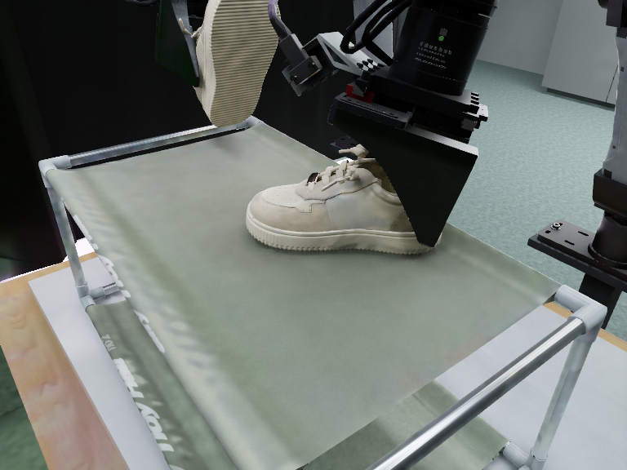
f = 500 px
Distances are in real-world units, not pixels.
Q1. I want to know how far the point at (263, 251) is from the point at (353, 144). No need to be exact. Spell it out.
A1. Sixty-six centimetres.

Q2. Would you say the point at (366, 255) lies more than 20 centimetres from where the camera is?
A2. Yes.

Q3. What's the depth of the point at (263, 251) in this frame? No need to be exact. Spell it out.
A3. Forty-one centimetres.

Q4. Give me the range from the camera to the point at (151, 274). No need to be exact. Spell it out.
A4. Thirty-eight centimetres.

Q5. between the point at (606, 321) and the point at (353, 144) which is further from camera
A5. The point at (353, 144).

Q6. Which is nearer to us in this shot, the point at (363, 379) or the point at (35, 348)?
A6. The point at (363, 379).

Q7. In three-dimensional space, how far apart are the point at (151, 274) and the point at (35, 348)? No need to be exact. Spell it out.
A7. Thirty-two centimetres.

